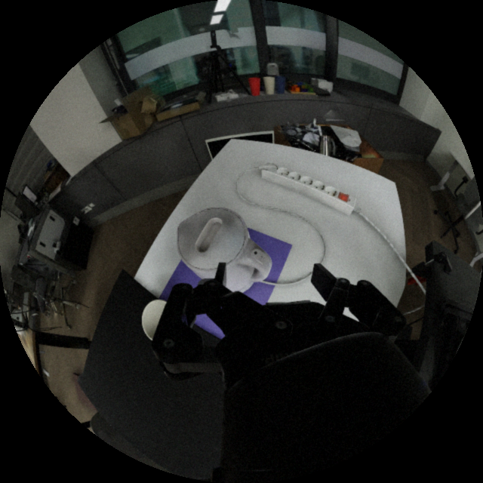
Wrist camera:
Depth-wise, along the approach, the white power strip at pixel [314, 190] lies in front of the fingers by 12.8 inches.
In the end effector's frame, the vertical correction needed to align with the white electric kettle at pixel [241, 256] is 0.6 inches down.
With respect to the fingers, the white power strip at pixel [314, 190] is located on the right.
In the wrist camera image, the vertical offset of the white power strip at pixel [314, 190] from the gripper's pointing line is 3.7 inches up.
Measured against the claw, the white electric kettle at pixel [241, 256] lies left.
